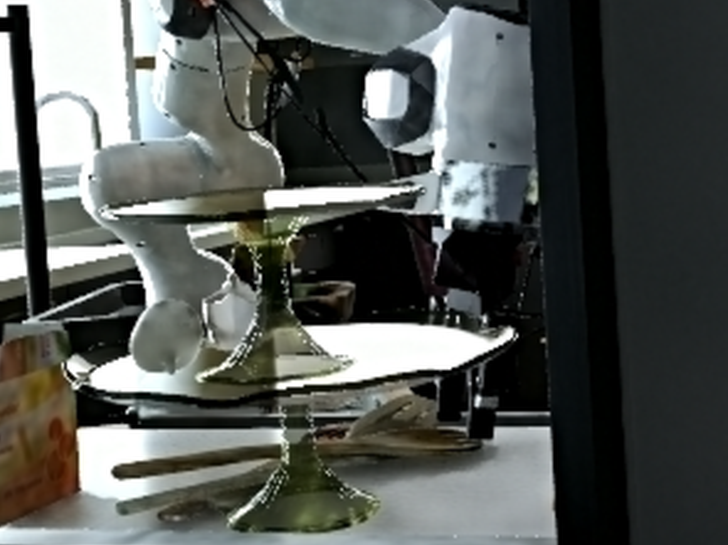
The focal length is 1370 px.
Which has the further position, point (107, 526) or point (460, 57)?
point (460, 57)

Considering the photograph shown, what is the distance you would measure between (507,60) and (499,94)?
0.03 metres

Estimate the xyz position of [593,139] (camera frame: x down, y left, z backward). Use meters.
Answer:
(-0.054, -0.094, -0.553)

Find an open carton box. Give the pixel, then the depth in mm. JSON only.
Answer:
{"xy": [18, 408], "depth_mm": 1045}

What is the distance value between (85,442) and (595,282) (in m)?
0.84

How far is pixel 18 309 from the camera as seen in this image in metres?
2.89

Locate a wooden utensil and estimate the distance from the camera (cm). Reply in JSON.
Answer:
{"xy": [376, 442], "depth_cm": 111.4}

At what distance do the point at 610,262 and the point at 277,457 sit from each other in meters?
0.55

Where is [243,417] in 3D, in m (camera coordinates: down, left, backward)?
(0.162, 0.133, -1.568)

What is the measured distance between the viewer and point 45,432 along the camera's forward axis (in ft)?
3.53

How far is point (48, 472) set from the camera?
3.545 ft

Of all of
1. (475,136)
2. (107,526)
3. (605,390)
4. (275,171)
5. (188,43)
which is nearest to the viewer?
(605,390)

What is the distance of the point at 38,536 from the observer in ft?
2.04

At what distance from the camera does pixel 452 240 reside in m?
1.10

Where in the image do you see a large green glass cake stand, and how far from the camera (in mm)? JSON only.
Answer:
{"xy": [282, 504], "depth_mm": 963}

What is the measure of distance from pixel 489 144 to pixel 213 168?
26.45 inches

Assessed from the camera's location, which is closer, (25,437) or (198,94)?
(25,437)

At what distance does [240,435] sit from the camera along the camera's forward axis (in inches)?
50.01

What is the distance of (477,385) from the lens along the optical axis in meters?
1.09

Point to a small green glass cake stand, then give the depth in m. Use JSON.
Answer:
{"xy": [280, 356], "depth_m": 0.914}

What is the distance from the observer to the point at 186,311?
37.73 inches
